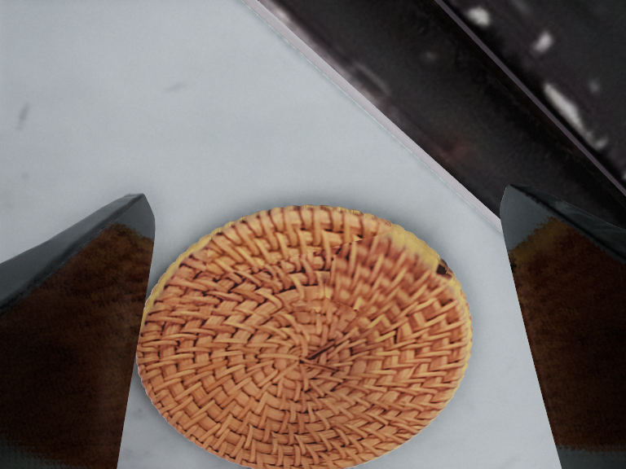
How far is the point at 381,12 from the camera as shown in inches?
6.56

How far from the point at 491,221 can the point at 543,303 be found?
5.8 cm

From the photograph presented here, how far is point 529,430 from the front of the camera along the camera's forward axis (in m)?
0.22

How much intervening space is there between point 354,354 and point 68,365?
0.339 feet

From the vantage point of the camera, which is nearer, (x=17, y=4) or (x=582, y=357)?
(x=582, y=357)

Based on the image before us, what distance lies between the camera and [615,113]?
0.16m

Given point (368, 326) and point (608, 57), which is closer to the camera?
point (608, 57)

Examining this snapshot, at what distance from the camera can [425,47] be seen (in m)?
0.17

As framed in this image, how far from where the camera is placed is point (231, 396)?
19.7 cm

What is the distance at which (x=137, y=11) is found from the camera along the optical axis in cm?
14.8

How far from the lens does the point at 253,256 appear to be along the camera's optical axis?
0.17 metres

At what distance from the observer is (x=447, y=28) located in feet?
0.55

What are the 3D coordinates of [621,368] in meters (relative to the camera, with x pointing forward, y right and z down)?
(0.095, 0.046, 0.020)

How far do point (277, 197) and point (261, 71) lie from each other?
3.5 cm

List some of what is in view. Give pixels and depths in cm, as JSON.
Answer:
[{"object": "light brown woven coaster", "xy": [248, 324], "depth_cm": 18.4}]

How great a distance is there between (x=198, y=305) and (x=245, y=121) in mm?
54

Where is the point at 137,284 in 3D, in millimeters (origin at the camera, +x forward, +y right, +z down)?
(139, -39, 11)

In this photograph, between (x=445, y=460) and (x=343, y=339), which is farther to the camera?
(x=445, y=460)
